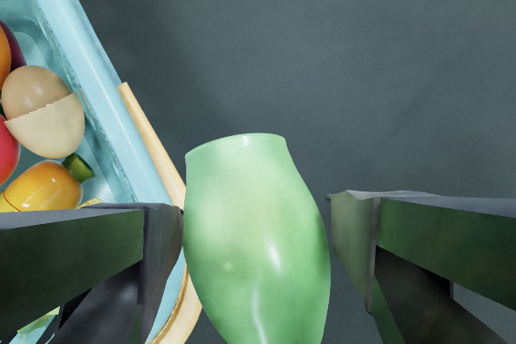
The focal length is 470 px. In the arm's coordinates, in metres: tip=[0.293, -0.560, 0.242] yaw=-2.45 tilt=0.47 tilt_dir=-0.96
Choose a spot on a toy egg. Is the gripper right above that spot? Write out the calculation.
Toy egg: pixel (41, 81)
Spot straight below the gripper: (236, 210)
Error right in the image ≈ -0.104 m
Error up in the image ≈ 0.068 m
Image right, in the arm's axes = (cos(yaw), sin(yaw)) = (cos(-2.45), sin(-2.45)) = (-0.770, -0.638)
Image up, in the arm's axes = (-sin(yaw), cos(yaw)) = (0.638, -0.770)
Move = error right × image right + error up × image up = -0.104 × (-0.770, -0.638) + 0.068 × (0.638, -0.770) = (0.123, 0.014) m
Goal = tip + move = (0.293, -0.560) + (0.123, 0.014) = (0.416, -0.546) m
Length of the move = √(0.123² + 0.014²) = 0.124 m
Lined up (within 0.02 m)? 0.124 ≥ 0.02, so no
